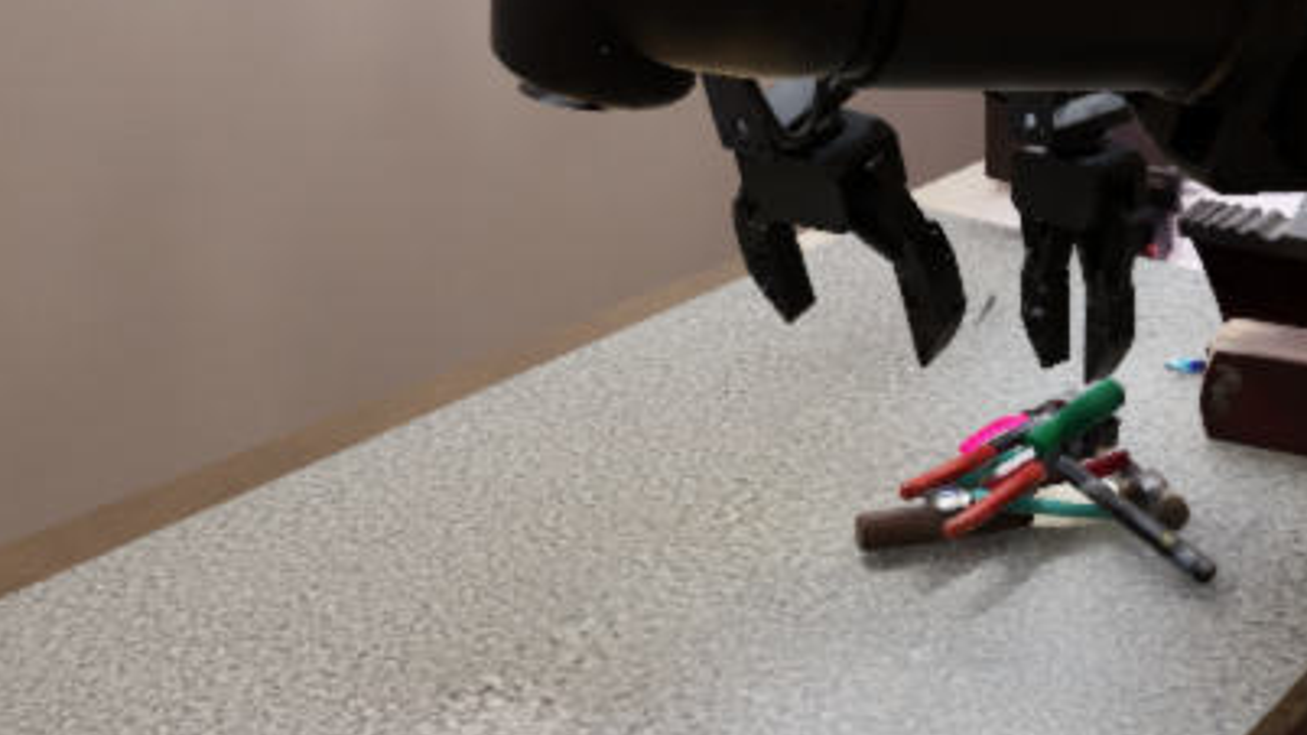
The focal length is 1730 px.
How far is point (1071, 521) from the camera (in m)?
1.236
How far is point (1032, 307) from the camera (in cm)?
126.3
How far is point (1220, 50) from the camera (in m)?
0.641
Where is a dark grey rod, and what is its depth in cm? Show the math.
Position in the image: (1152, 534)
Endpoints: (1058, 462), (1213, 578)
Size in the image = √((1213 − 1058)² + (578 − 462)²) = 194 px
Real size ≈ 14.2 cm
Depth = focal length × real size ÷ size in the image = 1730 × 14.2 ÷ 194 = 126.6 cm
